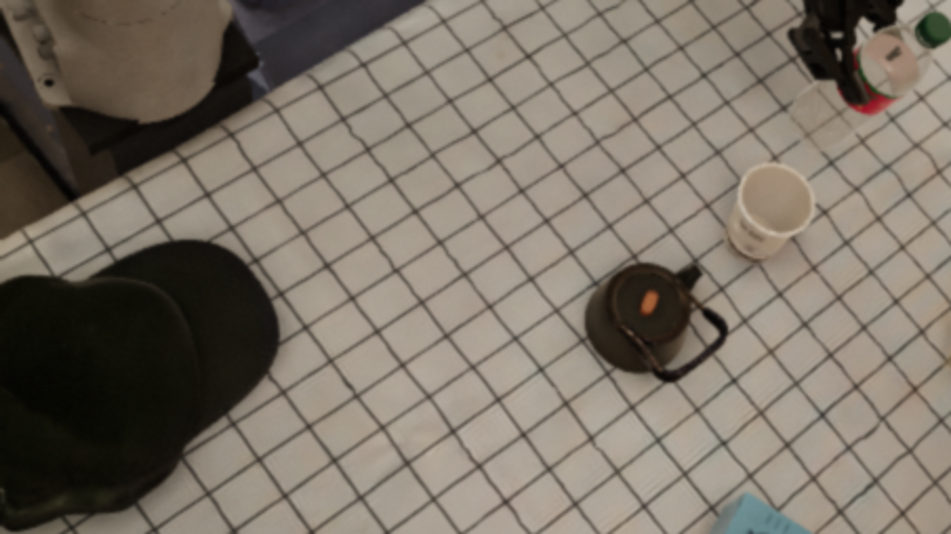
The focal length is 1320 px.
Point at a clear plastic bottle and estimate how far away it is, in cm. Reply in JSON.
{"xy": [884, 53], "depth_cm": 115.8}
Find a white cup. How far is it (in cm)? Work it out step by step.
Pixel: (760, 207)
Opposite edges: (755, 264), (787, 166)
Span in pixels = √((787 - 755)² + (264 - 166)²) = 103 px
True span ≈ 10.2 cm
Distance from the camera = focal length · true span / span in pixels = 1320 · 10.2 / 103 = 130.7 cm
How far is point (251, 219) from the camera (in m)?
1.178
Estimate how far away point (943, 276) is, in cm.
133.3
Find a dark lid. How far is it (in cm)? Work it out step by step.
Pixel: (653, 293)
Opposite edges: (616, 304), (679, 304)
Span in pixels = 679 - 616 = 63 px
True span ≈ 5.7 cm
Distance from the camera = focal length · true span / span in pixels = 1320 · 5.7 / 63 = 119.4 cm
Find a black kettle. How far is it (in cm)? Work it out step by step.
Pixel: (642, 358)
Opposite edges: (595, 352), (698, 301)
Span in pixels = √((698 - 595)² + (352 - 301)²) = 115 px
True span ≈ 10.5 cm
Distance from the camera = focal length · true span / span in pixels = 1320 · 10.5 / 115 = 120.5 cm
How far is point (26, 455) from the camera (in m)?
1.008
